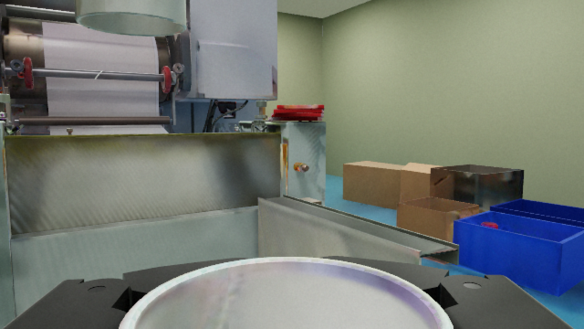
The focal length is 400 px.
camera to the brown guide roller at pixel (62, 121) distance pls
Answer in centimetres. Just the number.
107.1
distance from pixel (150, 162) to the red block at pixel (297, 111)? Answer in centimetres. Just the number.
22.5
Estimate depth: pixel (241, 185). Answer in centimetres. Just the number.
61.0
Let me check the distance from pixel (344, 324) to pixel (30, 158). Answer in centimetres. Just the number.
45.8
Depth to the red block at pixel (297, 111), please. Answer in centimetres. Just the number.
60.9
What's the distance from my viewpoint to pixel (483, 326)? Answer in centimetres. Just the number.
11.4
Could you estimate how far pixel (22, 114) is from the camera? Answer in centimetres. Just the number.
114.8
